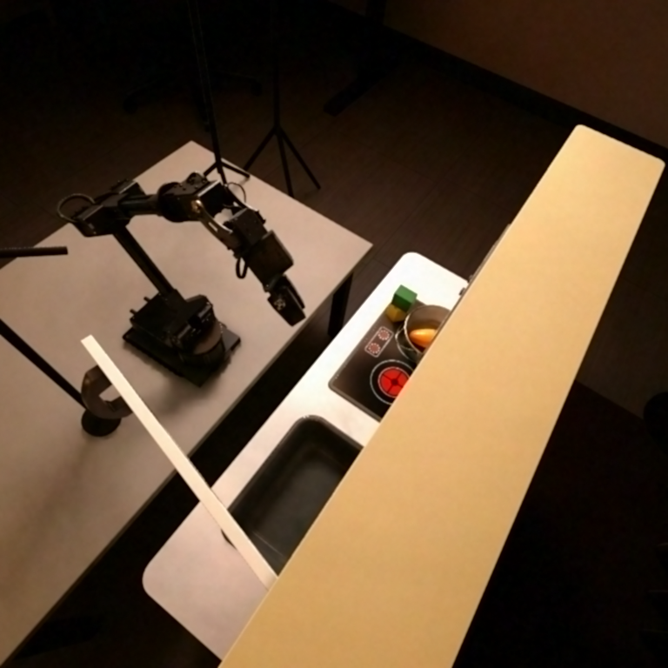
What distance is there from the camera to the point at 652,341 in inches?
63.06

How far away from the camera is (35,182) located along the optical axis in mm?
1727

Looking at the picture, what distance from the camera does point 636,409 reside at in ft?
4.769

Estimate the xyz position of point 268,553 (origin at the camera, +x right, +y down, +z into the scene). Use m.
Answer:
(-0.105, 0.350, 0.692)

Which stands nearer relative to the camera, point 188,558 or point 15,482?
point 188,558

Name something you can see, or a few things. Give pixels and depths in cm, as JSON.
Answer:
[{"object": "green block", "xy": [404, 295], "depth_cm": 81.5}]

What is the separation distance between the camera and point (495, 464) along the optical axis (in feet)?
1.121

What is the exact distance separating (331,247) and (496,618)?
3.406 feet

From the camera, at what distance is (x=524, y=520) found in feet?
4.053

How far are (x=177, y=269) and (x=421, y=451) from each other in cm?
86.3

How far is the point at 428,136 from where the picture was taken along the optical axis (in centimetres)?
210.0

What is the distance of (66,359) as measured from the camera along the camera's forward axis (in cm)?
89.9

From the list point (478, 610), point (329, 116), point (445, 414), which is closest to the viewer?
point (445, 414)

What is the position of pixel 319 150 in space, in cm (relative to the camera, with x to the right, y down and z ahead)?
(-6.5, -83.4, 197.7)

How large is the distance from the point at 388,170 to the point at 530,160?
0.714 metres

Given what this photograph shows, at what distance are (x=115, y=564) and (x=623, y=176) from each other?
1325 mm

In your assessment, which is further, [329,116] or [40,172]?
[329,116]

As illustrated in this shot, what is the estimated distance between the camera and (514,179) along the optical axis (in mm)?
1997
